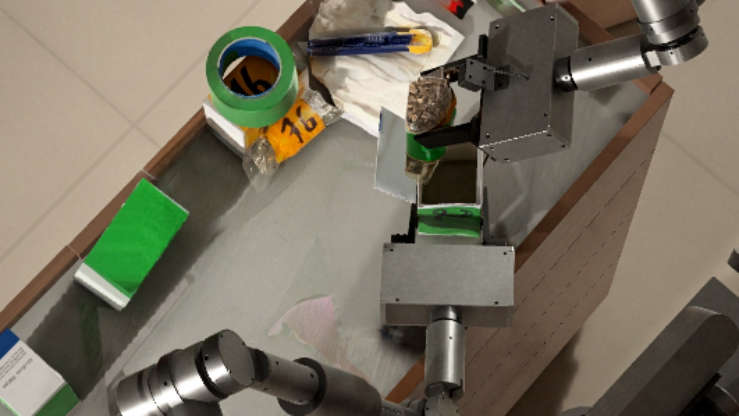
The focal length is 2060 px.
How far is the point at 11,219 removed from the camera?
3.531 metres

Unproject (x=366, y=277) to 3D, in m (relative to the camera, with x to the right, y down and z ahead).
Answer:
(-0.003, 0.082, 2.448)

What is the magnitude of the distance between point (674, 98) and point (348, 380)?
1.632 m

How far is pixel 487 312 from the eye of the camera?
2296 mm

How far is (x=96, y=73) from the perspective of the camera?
360.9 cm

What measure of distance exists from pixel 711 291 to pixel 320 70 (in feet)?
2.466

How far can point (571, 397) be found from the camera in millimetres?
3414

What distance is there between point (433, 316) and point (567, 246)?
39.6 cm

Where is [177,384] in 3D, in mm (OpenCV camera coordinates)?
(-179, 165, 1931)

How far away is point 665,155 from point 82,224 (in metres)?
1.005

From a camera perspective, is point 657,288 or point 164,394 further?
point 657,288

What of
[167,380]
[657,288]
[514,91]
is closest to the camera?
[167,380]

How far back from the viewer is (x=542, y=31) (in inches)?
82.58

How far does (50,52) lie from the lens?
11.886ft

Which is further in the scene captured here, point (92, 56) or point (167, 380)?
point (92, 56)

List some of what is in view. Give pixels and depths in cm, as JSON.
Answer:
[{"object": "green white carton", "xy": [3, 365], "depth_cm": 231.0}, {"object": "green box", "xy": [146, 219], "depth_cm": 236.7}, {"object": "brown wooden furniture", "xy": [549, 238], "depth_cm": 246.2}]

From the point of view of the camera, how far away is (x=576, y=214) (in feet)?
8.270

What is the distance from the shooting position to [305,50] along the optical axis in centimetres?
252.0
